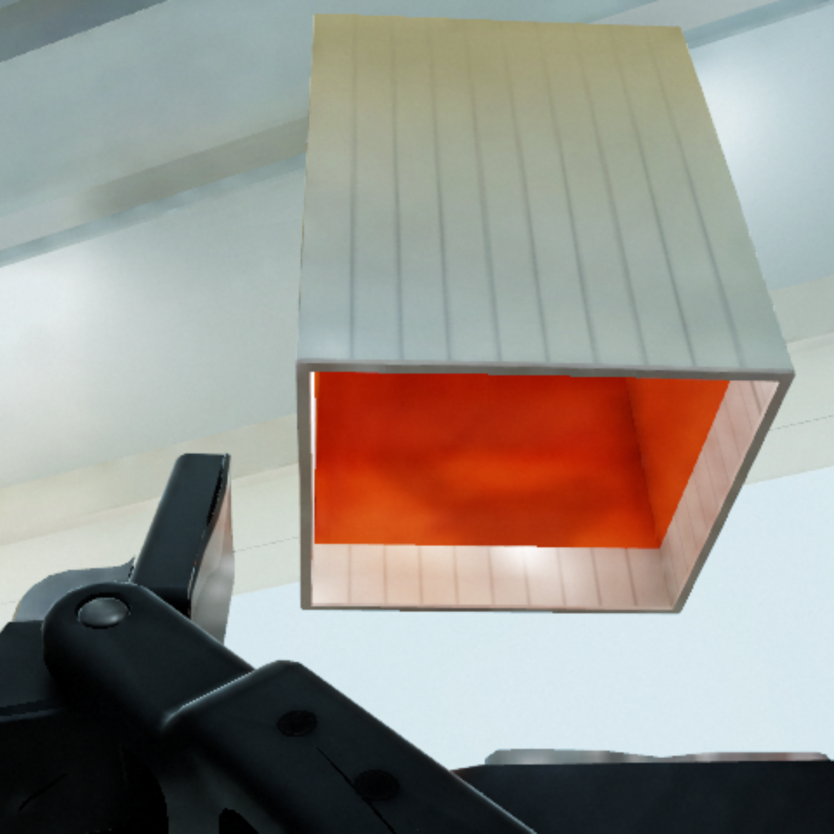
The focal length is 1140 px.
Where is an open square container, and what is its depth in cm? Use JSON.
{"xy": [476, 435], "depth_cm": 24.0}
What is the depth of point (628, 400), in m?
0.248
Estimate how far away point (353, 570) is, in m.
0.217
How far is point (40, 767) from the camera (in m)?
0.106
